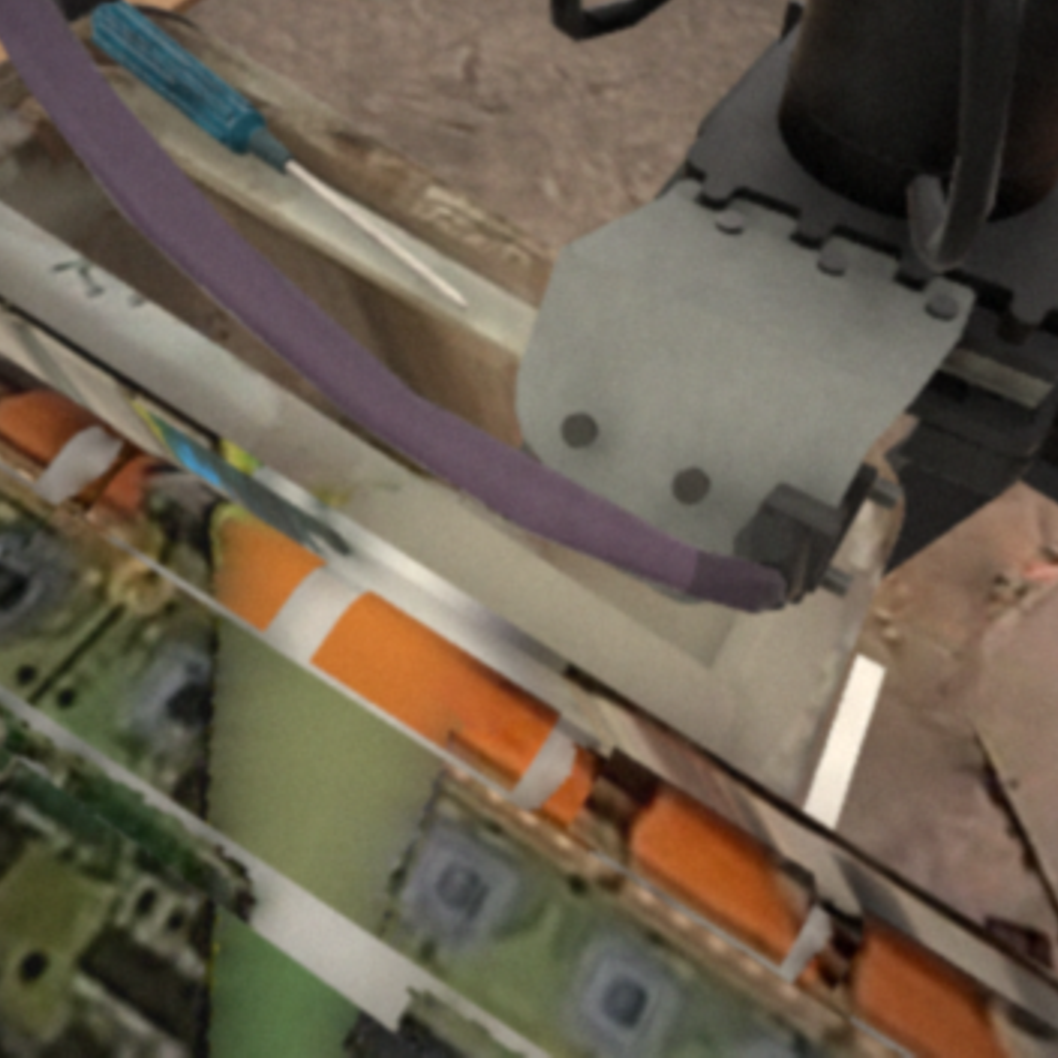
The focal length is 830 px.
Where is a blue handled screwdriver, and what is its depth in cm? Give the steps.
Position in the image: (127, 43)
Edges: (93, 9), (467, 309)
Size in pixels = sqrt((467 - 93)**2 + (309 - 9)**2) = 479 px
True size ~ 19.4 cm
Distance = focal length * true size / size in pixels = 830 * 19.4 / 479 = 33.6 cm
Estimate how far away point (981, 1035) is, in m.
0.196
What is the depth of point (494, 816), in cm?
20.0
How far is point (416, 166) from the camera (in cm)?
35.5
